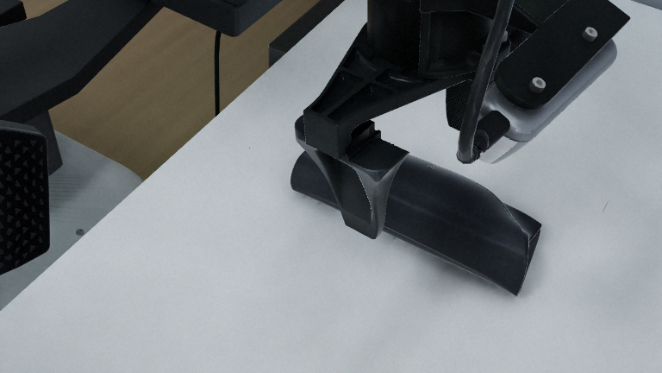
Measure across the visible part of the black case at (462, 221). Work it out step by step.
Physical size ≈ 6.1 cm
Endpoints: (444, 260), (480, 184)
Size in pixels = √((480 − 444)² + (260 − 184)²) = 84 px
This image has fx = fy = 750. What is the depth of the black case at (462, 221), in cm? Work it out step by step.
Distance from the camera = focal length × physical size ÷ size in pixels = 750 × 6.1 ÷ 84 = 54.5 cm
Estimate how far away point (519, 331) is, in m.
0.486
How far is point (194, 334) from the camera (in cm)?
47.2
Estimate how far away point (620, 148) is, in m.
0.613
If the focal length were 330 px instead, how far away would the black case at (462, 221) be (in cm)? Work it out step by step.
Distance from the camera = focal length × physical size ÷ size in pixels = 330 × 6.1 ÷ 84 = 24.0 cm
